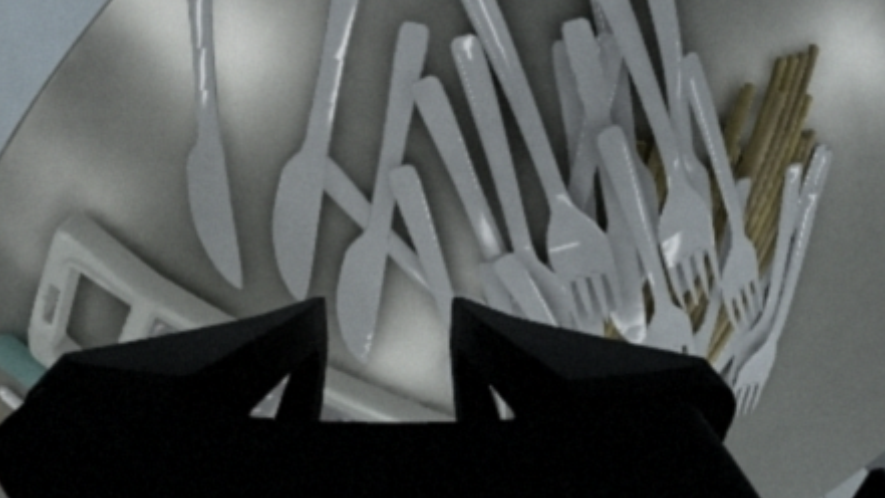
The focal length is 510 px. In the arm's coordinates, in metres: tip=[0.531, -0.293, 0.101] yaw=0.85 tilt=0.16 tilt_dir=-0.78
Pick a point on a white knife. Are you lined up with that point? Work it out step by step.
White knife: pixel (207, 219)
Where the gripper would land: (394, 177)
Gap right in the picture ≈ -0.082 m
Gap up in the picture ≈ -0.022 m
Picture right, in the arm's axes = (cos(yaw), sin(yaw)) = (cos(0.85), sin(0.85)) = (0.660, 0.751)
Picture up, in the arm's axes = (-sin(yaw), cos(yaw)) = (-0.751, 0.660)
Move = gap right · picture right + gap up · picture up = -0.082 · (0.660, 0.751) + (-0.022) · (-0.751, 0.660) = (-0.038, -0.076) m
Target = tip + move = (0.531, -0.293) + (-0.038, -0.076) = (0.493, -0.369) m
Length of the move = √((-0.038)² + (-0.076)²) = 0.085 m
Lined up (within 0.02 m)? 0.085 ≥ 0.02, so no
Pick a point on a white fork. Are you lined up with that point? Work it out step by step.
White fork: pixel (691, 223)
Where the gripper would land: (394, 177)
Gap right in the picture ≈ 0.129 m
Gap up in the picture ≈ -0.015 m
Picture right, in the arm's axes = (cos(yaw), sin(yaw)) = (cos(0.85), sin(0.85)) = (0.660, 0.751)
Picture up, in the arm's axes = (-sin(yaw), cos(yaw)) = (-0.751, 0.660)
Move = gap right · picture right + gap up · picture up = 0.129 · (0.660, 0.751) + (-0.015) · (-0.751, 0.660) = (0.096, 0.087) m
Target = tip + move = (0.531, -0.293) + (0.096, 0.087) = (0.627, -0.206) m
Length of the move = √(0.096² + 0.087²) = 0.130 m
Lined up (within 0.02 m)? 0.130 ≥ 0.02, so no
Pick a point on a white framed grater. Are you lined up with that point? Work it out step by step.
White framed grater: pixel (73, 237)
Where the gripper would land: (394, 177)
Gap right in the picture ≈ -0.145 m
Gap up in the picture ≈ -0.024 m
Picture right, in the arm's axes = (cos(yaw), sin(yaw)) = (cos(0.85), sin(0.85)) = (0.660, 0.751)
Picture up, in the arm's axes = (-sin(yaw), cos(yaw)) = (-0.751, 0.660)
Move = gap right · picture right + gap up · picture up = -0.145 · (0.660, 0.751) + (-0.024) · (-0.751, 0.660) = (-0.078, -0.125) m
Target = tip + move = (0.531, -0.293) + (-0.078, -0.125) = (0.453, -0.418) m
Length of the move = √((-0.078)² + (-0.125)²) = 0.147 m
Lined up (within 0.02 m)? 0.147 ≥ 0.02, so no
